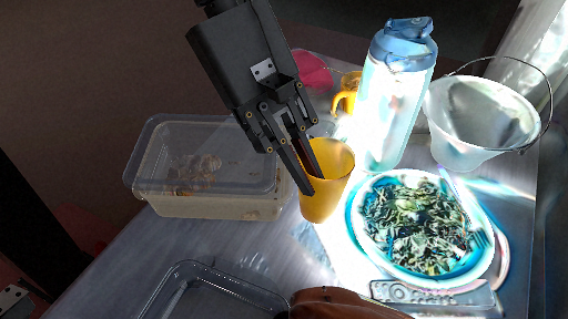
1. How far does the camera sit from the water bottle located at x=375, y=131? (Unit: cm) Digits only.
65.6
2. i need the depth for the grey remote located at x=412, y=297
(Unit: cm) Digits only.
55.8
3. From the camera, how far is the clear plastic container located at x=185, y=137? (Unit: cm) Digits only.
67.3
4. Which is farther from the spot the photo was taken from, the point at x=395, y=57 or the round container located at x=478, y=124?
round container located at x=478, y=124
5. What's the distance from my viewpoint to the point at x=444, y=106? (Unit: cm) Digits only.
76.6
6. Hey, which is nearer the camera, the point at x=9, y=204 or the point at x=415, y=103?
point at x=415, y=103
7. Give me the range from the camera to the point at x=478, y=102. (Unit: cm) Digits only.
75.9
